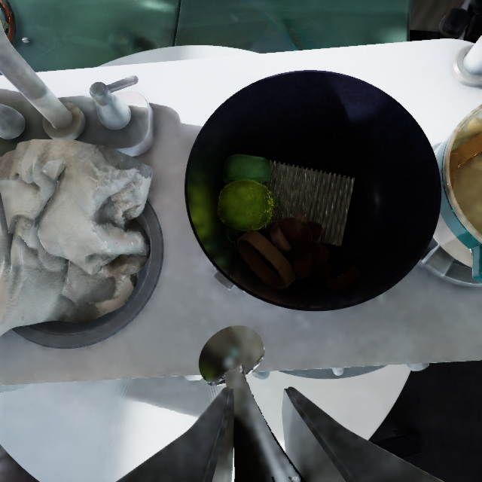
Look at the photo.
**Question:** In the left-right direction, how far is the round yellow-green toy seen at x=240, y=196 from the fingers? Give it in millimeters.
**Answer:** 4 mm to the left

**Question:** In the left-right direction, how far is the dark red toy seen at x=306, y=259 from the fingers? Give it in millimeters.
**Answer:** 43 mm to the right

**Question:** In the left-right direction, how far is the brown band seen at x=257, y=269 from the fingers? Give it in millimeters.
**Answer:** 8 mm to the right

